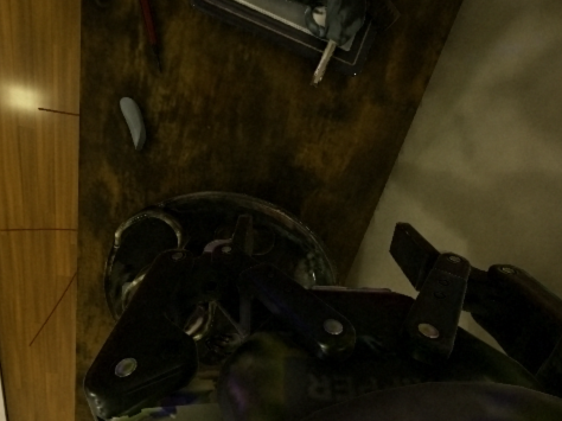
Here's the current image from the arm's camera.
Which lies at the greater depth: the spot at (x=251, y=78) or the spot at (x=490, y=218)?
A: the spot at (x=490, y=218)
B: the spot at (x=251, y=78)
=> B: the spot at (x=251, y=78)
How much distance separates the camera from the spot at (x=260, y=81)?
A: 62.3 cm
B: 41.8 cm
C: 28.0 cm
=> C: 28.0 cm
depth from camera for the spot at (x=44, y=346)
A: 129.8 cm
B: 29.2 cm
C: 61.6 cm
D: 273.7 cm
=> A: 129.8 cm
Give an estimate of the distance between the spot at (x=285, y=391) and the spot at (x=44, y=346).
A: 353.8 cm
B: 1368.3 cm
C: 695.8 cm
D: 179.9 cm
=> D: 179.9 cm
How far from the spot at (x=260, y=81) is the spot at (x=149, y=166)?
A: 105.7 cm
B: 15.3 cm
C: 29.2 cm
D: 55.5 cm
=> B: 15.3 cm
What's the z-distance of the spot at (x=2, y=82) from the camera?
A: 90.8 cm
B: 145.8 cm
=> A: 90.8 cm
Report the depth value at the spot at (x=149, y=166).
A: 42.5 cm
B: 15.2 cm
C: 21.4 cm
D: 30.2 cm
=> D: 30.2 cm
